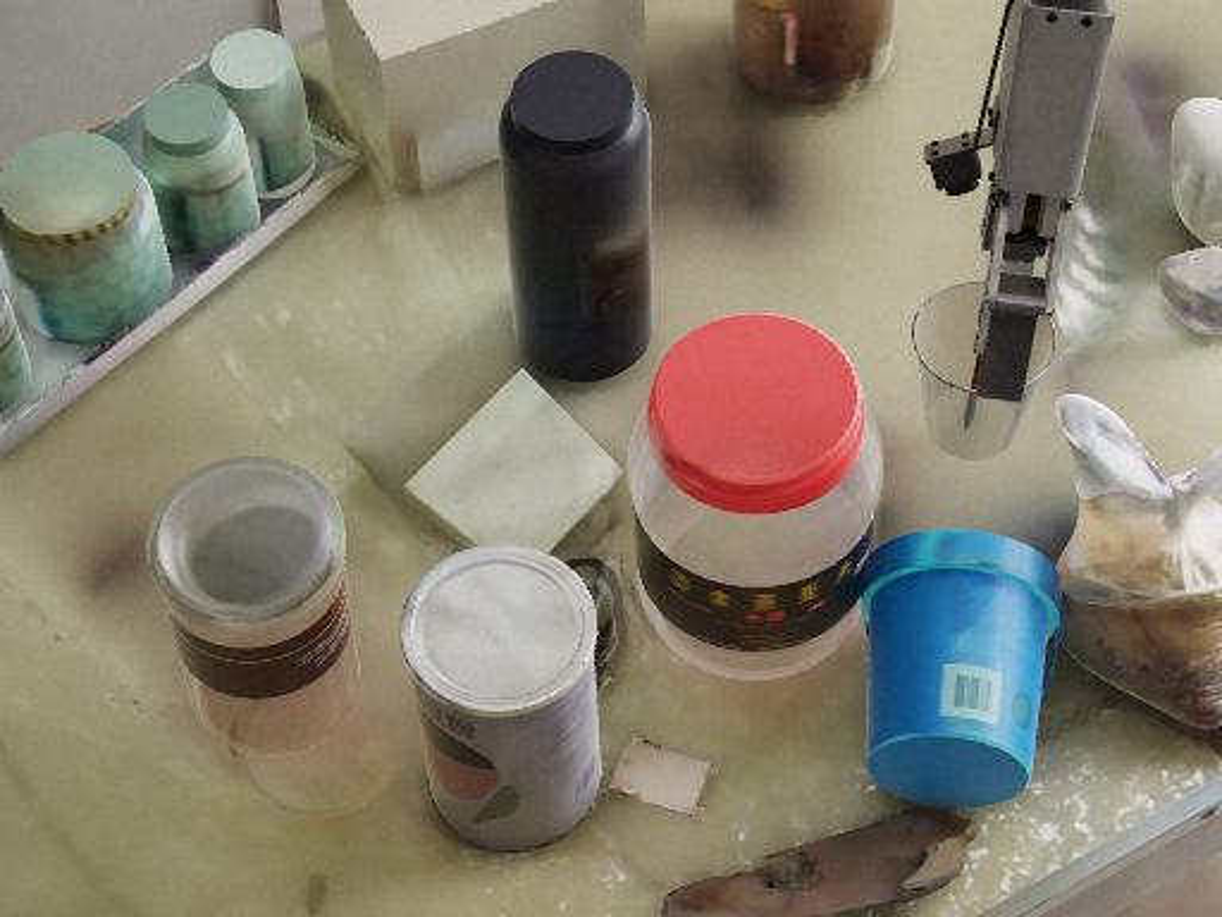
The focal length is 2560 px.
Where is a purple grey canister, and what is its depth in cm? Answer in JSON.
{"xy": [480, 610], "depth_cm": 136.8}
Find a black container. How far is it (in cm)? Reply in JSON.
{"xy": [562, 263], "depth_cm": 156.0}
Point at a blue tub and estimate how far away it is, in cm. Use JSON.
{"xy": [974, 679], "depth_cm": 141.5}
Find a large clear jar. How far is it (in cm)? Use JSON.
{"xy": [776, 595], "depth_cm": 144.2}
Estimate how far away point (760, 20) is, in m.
1.750
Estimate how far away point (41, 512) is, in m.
1.611
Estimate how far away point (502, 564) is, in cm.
138.4
